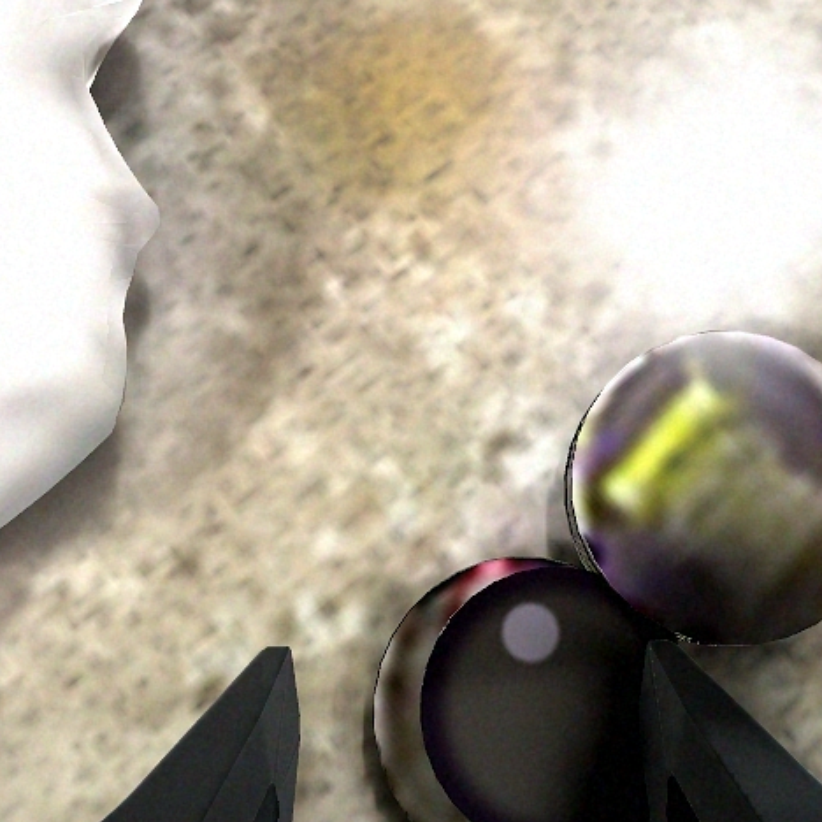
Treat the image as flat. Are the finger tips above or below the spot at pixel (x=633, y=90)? The finger tips appear below the spot at pixel (x=633, y=90) in the image.
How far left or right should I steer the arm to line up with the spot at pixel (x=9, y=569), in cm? 6.1cm to the left or so.
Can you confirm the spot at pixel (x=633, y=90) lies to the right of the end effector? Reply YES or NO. YES
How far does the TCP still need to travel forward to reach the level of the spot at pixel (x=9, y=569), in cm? Around 1.8cm forward.
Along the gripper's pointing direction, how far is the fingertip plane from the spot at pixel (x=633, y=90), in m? That'd be 0.065m.
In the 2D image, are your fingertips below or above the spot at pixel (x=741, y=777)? The fingertips appear above the spot at pixel (x=741, y=777) in the 2D image.
